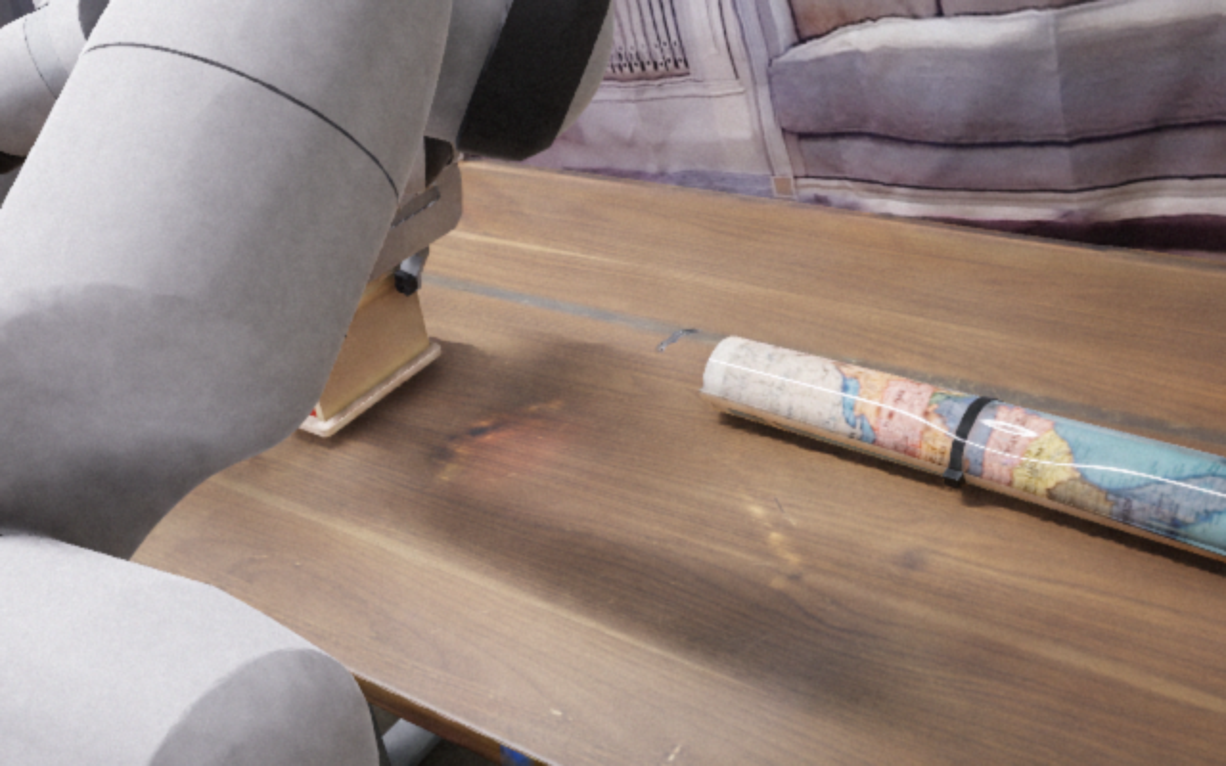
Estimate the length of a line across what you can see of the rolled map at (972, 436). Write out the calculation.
Physical size ≈ 7.0 cm
Endpoints: (958, 490), (984, 396)
Size in the image = sqrt((984 - 958)^2 + (490 - 396)^2) = 98 px
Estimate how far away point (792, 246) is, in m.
1.356
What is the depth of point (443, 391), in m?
1.214
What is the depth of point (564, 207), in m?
1.524
